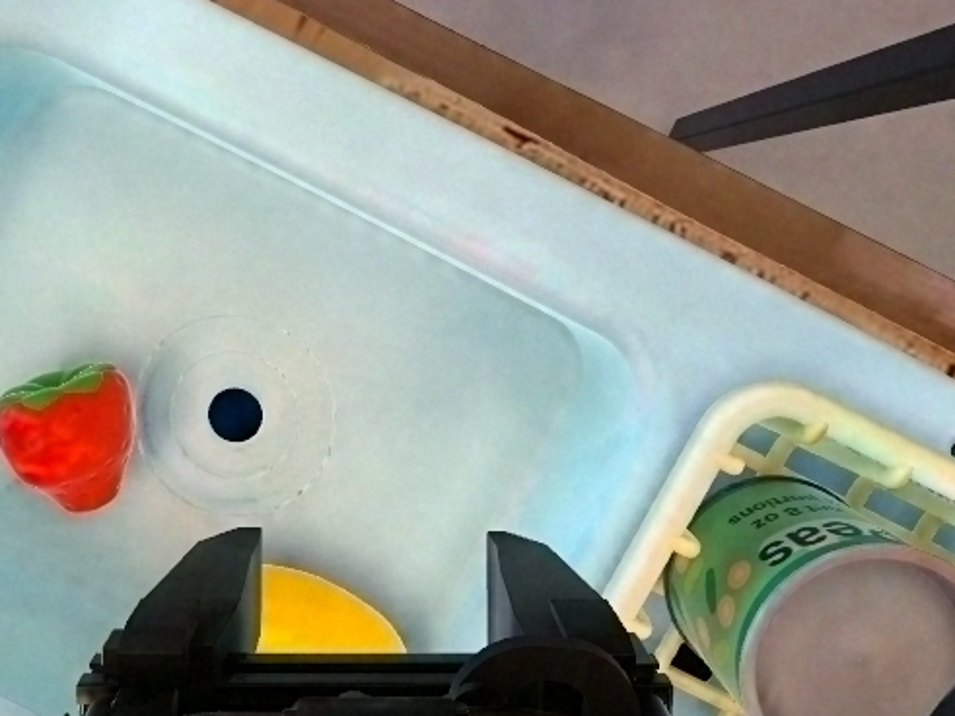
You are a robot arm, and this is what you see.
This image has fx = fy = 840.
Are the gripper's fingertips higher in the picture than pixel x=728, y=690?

Yes

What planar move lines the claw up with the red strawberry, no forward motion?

Left by 9.3 centimeters, up by 2.4 centimeters

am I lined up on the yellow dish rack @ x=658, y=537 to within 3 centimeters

No

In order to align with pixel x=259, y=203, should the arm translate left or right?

Left

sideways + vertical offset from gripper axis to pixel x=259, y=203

Left by 3.7 centimeters, up by 8.4 centimeters

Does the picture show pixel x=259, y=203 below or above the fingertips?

Above

